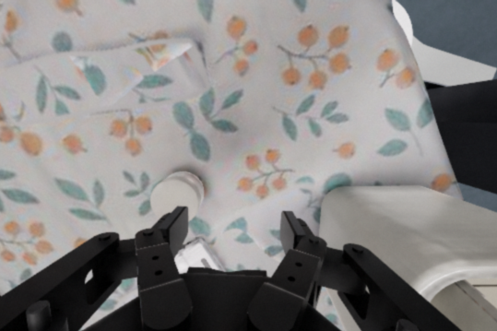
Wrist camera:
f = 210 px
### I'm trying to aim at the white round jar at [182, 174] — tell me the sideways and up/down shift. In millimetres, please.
64 millimeters to the left; 13 millimeters up

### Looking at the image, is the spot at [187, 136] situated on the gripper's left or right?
left

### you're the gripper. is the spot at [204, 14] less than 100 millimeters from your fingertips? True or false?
false

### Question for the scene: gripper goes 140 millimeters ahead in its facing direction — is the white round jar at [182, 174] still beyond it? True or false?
false

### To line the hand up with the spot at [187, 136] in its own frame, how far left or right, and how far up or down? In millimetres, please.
60 millimeters to the left; 55 millimeters up

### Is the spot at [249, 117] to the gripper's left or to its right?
right

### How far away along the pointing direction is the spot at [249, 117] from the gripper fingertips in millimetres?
107 millimeters

